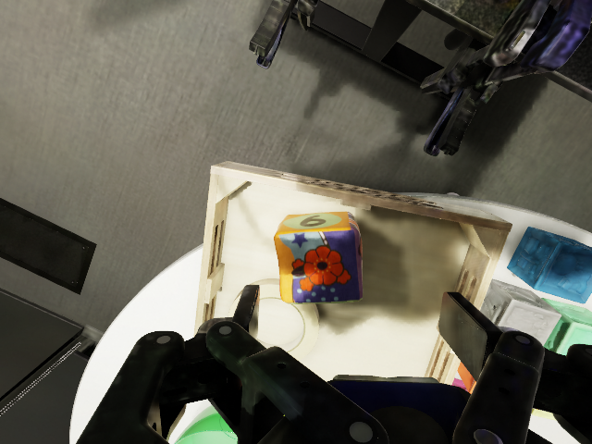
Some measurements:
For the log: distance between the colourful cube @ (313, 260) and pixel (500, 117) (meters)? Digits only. 0.992
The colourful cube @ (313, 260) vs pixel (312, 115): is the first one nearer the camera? yes
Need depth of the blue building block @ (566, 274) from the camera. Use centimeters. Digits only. 32.8
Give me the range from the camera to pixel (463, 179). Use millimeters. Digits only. 1067
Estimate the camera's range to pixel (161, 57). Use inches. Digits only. 41.3
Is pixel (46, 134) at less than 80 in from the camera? yes
